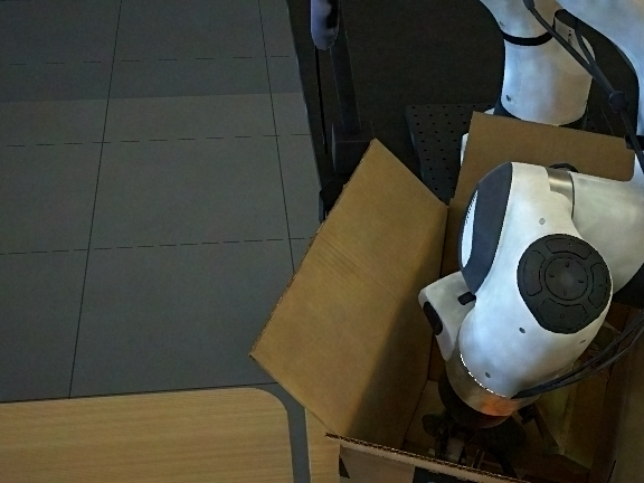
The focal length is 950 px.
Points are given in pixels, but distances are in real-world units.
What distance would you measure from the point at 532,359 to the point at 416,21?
125.7 centimetres

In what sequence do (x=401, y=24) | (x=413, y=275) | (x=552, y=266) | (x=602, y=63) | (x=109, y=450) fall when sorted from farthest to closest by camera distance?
(x=401, y=24)
(x=602, y=63)
(x=109, y=450)
(x=413, y=275)
(x=552, y=266)

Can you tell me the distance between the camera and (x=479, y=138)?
3.195ft

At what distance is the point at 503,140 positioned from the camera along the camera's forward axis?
969mm

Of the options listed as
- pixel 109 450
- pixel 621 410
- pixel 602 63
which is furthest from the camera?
pixel 602 63

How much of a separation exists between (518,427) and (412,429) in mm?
118

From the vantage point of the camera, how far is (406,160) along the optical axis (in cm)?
146.3

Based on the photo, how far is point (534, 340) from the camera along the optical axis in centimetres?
67.0

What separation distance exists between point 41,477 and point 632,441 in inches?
24.55

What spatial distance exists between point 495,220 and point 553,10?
1.599 feet

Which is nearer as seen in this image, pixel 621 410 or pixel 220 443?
pixel 621 410

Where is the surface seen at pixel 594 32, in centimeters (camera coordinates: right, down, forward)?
(52.0, -39.9, 181.3)

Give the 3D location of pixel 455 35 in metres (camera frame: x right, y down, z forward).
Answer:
(0.252, -0.389, 1.796)

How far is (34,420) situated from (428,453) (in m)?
0.45

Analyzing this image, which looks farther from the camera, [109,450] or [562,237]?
[109,450]

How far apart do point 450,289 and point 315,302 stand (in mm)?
120

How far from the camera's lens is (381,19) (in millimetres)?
1842

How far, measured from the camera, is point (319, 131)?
1.52 m

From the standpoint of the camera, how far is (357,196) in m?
0.89

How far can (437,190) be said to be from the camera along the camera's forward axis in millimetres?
1380

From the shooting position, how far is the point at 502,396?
0.76m

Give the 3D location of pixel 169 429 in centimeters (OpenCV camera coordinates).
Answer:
(-17.2, 21.2, 107.9)

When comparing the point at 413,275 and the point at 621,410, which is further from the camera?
the point at 413,275
